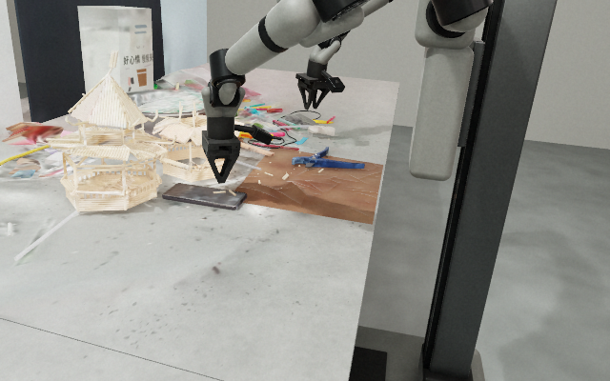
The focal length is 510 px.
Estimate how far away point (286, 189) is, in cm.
116.7
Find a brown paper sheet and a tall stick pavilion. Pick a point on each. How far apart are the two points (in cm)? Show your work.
Brown paper sheet: pixel (352, 202), depth: about 113.4 cm
Tall stick pavilion: pixel (124, 186), depth: about 98.7 cm
Difference in the image plane: about 46.0 cm
Depth difference = 113.4 - 98.7 = 14.7 cm
Total distance = sqrt(difference in the image plane^2 + depth difference^2) = sqrt(46.0^2 + 14.7^2) = 48.3 cm
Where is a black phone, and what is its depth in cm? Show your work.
Position in the image: (192, 194)
Edge pixels: (166, 190), (242, 202)
Size in the image = sqrt((242 - 166)^2 + (202 - 190)^2) = 77 px
Real size: about 17.3 cm
Depth = focal length * real size / size in the image = 510 * 17.3 / 77 = 114.6 cm
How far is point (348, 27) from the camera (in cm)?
76.7
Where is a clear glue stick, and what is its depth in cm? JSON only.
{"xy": [24, 252], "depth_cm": 83.0}
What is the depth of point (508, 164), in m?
1.088
